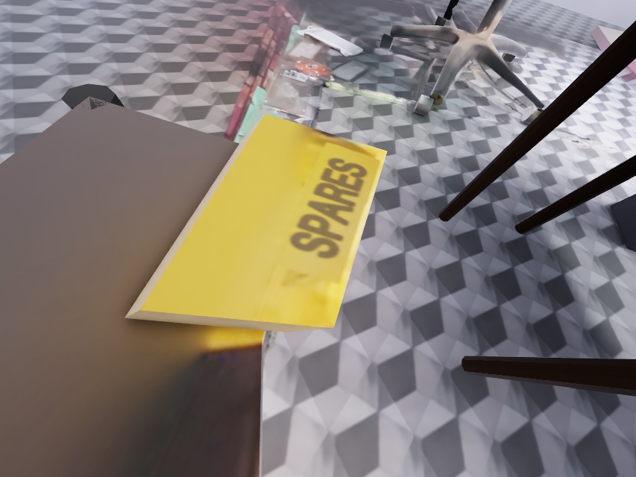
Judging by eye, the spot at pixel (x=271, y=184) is 12 centimeters from the camera.
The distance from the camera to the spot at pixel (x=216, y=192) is 12 centimeters.
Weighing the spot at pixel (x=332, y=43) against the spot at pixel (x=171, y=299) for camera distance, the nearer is the spot at pixel (x=171, y=299).
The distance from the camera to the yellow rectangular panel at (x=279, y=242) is 11 centimeters.
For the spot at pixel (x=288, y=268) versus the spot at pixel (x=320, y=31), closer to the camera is the spot at pixel (x=288, y=268).
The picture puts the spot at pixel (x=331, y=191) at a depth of 12 centimeters.
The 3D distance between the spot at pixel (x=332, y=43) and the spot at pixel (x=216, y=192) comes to 97 centimeters.
